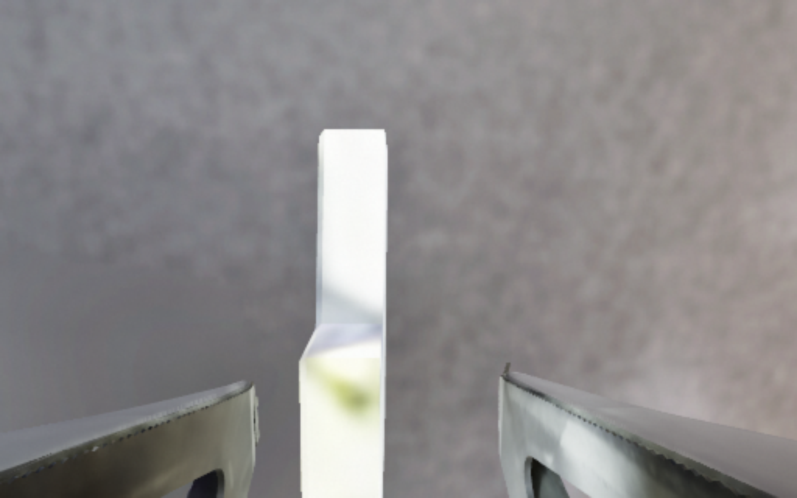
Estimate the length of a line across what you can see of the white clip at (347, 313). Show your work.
Real size ≈ 1.2 cm
Edge pixels: (316, 313), (385, 314)
Size in pixels = √((385 - 316)² + (314 - 313)²) = 69 px
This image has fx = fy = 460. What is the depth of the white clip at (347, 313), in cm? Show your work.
Depth = focal length × real size / size in pixels = 460 × 1.2 / 69 = 8.0 cm
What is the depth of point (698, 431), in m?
0.04
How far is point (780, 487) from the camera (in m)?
0.03
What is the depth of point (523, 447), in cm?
7.3
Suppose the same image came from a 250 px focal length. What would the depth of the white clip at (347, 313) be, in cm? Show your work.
Depth = focal length × real size / size in pixels = 250 × 1.2 / 69 = 4.3 cm
